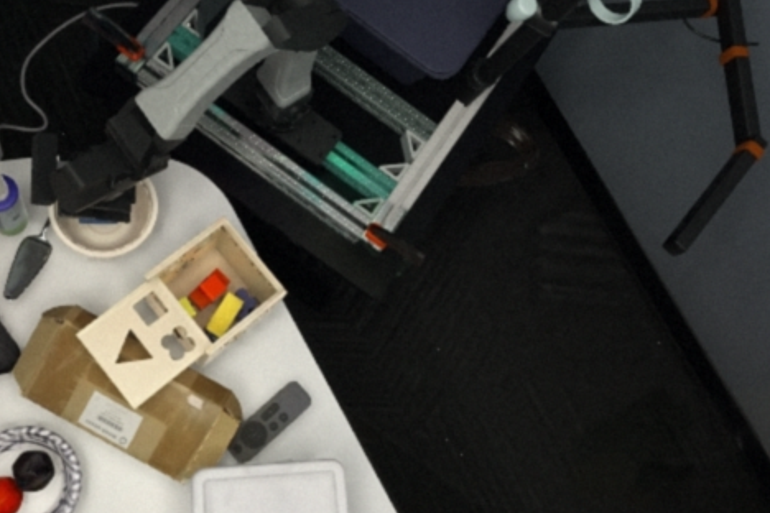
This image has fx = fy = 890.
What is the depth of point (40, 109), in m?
2.135
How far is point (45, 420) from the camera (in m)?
1.256
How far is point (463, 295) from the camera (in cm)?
222.4
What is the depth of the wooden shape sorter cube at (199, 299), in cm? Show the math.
Real size ≈ 25.6 cm
Endpoints: (107, 375), (256, 253)
Size in the image = √((256 − 107)² + (375 − 253)²) = 193 px
Depth = focal length × real size / size in the image = 890 × 25.6 / 193 = 118.1 cm
